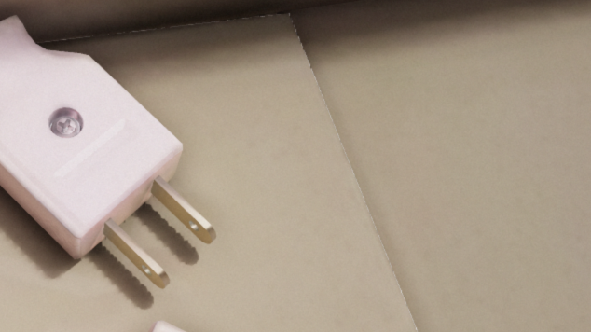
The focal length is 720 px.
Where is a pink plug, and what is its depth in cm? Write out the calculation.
Location: (57, 151)
Endpoints: (21, 206), (132, 96)
Apparent size = √((132 - 21)² + (206 - 96)²) = 156 px
Actual size ≈ 2.9 cm
Depth = focal length · actual size / apparent size = 720 · 2.9 / 156 = 13.4 cm
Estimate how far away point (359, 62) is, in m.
0.172
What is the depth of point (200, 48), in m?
0.161
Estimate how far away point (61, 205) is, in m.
0.125
